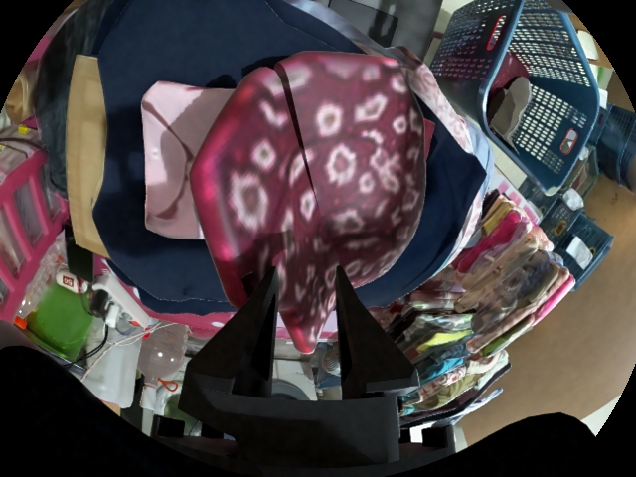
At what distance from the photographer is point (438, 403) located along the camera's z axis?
360mm

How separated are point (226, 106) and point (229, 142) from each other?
26mm

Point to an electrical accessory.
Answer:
(109,307)

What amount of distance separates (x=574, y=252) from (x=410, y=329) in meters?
1.185

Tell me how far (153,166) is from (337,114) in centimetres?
17.7

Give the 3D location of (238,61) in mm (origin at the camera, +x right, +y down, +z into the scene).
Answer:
(-69, -155, 157)

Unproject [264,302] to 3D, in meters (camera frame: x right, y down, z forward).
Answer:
(-0.024, 0.029, 0.101)

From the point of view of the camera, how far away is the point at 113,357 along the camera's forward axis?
36.8 cm

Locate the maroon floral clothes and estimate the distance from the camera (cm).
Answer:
[288,202], 15.3 cm

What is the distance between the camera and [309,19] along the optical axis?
0.152 m

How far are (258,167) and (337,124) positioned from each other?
0.263 ft

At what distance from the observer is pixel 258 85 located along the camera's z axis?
0.357 ft

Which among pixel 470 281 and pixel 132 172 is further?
pixel 470 281

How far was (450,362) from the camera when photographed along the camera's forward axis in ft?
1.306

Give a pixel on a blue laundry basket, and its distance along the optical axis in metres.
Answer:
[469, 93], 0.320 metres

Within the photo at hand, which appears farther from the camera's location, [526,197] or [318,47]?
[526,197]

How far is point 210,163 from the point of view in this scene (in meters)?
0.090

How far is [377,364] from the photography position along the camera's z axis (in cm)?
6.7

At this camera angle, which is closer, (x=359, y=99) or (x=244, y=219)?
(x=244, y=219)

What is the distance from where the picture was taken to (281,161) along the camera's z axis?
140 mm
